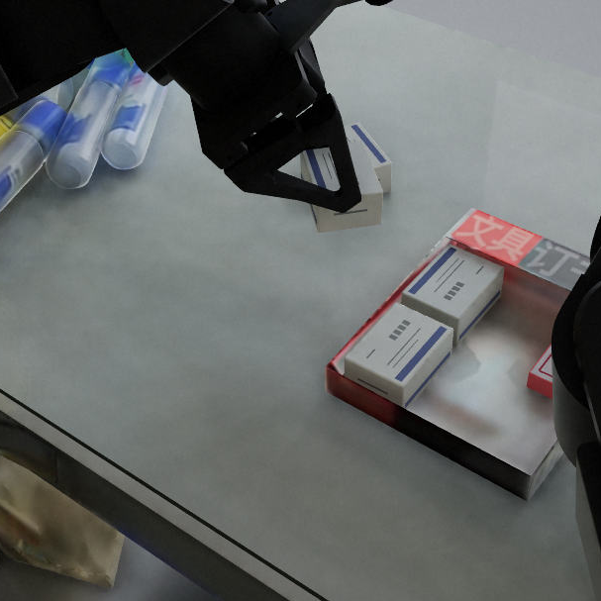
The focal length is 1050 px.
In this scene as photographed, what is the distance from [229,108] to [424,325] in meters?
0.162

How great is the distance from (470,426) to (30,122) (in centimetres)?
38.4

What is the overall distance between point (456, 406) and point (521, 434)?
3.9 centimetres

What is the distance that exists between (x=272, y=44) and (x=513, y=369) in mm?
226

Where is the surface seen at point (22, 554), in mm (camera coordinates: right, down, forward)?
(-276, 252, 1036)

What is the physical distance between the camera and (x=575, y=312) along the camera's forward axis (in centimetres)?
33.1

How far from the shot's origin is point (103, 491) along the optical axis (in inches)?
22.42

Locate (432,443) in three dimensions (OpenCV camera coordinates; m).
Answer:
(0.070, 0.076, 0.557)

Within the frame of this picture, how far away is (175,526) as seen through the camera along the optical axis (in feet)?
1.753

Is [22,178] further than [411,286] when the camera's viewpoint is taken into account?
Yes

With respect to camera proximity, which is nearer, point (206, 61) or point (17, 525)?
point (206, 61)

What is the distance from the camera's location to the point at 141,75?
782 millimetres

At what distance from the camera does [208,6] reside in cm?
49.7

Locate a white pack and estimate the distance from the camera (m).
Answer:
(334, 222), 0.613 m

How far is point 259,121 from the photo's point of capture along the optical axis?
0.529m

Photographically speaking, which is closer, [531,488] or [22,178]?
[531,488]

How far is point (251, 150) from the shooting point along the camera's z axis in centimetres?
55.1

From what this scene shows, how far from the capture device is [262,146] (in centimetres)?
55.2
